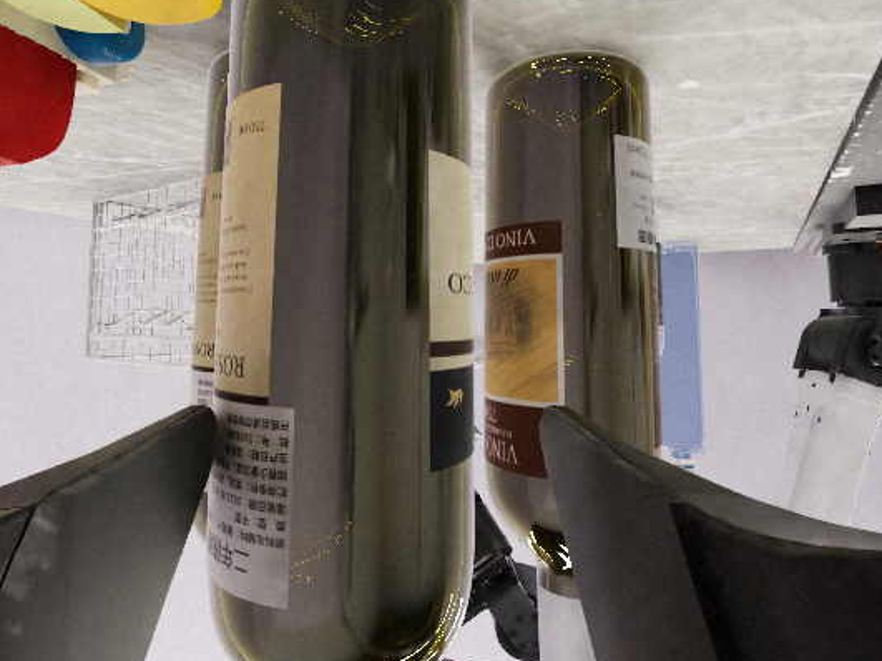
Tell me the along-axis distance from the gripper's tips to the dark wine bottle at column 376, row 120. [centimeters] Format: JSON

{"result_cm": 4.4}

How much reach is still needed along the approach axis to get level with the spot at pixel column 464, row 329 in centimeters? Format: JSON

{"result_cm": 1.8}

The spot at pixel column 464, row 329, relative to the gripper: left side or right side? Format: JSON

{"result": "right"}

